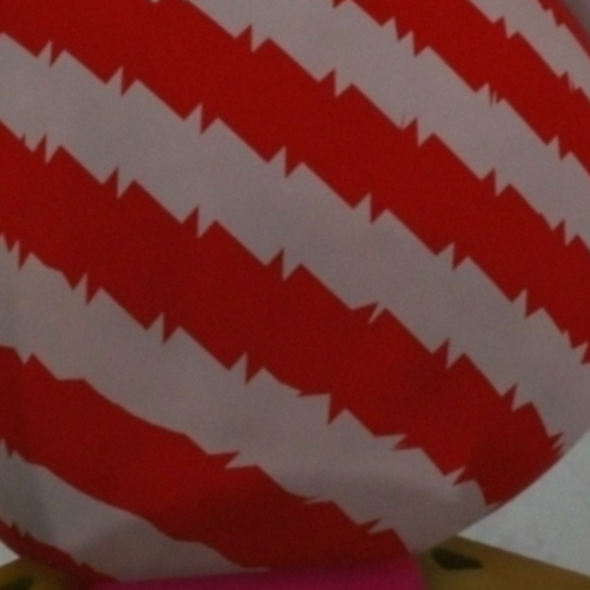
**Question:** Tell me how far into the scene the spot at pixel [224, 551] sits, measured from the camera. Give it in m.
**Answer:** About 0.063 m

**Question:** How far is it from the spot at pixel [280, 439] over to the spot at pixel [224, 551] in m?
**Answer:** About 0.015 m

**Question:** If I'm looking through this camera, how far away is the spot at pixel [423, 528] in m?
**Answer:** About 0.064 m

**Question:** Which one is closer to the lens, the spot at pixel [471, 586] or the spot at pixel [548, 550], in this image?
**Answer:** The spot at pixel [471, 586]

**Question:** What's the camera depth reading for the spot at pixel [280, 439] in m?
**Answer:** About 0.055 m

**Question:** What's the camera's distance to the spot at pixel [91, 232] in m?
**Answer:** About 0.056 m

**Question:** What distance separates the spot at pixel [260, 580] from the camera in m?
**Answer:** About 0.065 m

